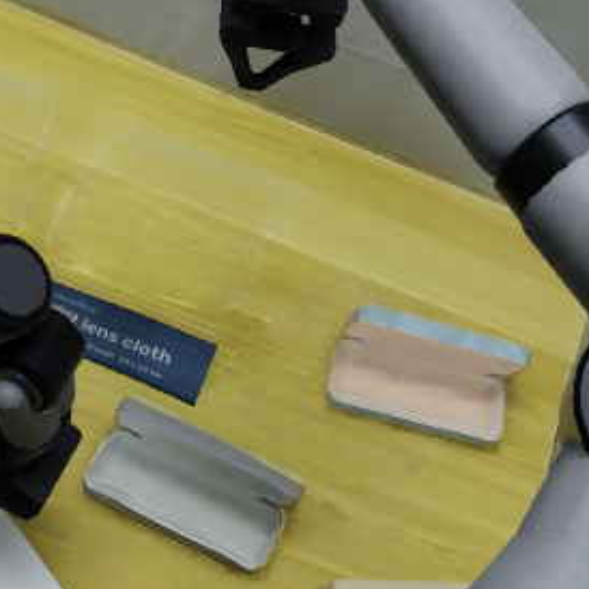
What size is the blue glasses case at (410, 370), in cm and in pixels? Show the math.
Real size ≈ 15.8 cm
Opposite edges: (335, 350), (506, 396)
Apparent size = √((506 − 335)² + (396 − 350)²) = 177 px
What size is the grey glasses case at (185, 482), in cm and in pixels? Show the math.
Real size ≈ 16.1 cm
Opposite edges: (103, 441), (281, 530)
Apparent size = √((281 − 103)² + (530 − 441)²) = 199 px
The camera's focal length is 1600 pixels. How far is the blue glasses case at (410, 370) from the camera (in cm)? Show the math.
Depth = focal length × real size ÷ apparent size = 1600 × 15.8 ÷ 177 = 142.8 cm
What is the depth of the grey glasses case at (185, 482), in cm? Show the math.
Depth = focal length × real size ÷ apparent size = 1600 × 16.1 ÷ 199 = 129.4 cm
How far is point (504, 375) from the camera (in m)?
1.420
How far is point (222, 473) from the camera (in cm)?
129.2
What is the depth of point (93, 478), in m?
1.281
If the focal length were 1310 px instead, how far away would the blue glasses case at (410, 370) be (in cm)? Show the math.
Depth = focal length × real size ÷ apparent size = 1310 × 15.8 ÷ 177 = 116.9 cm
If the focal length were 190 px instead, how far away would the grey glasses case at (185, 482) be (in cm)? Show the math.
Depth = focal length × real size ÷ apparent size = 190 × 16.1 ÷ 199 = 15.4 cm
